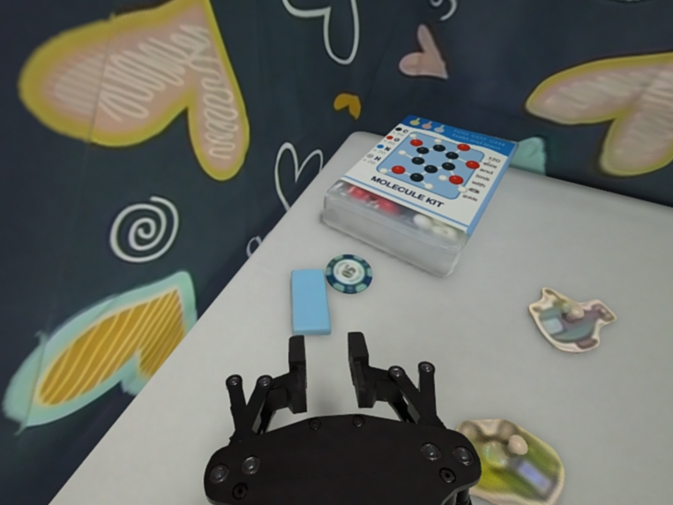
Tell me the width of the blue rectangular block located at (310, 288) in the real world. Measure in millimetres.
29
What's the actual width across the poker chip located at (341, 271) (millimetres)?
40
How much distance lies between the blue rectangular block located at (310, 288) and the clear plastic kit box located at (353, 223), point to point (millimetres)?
77
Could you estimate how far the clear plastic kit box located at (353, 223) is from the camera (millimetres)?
320
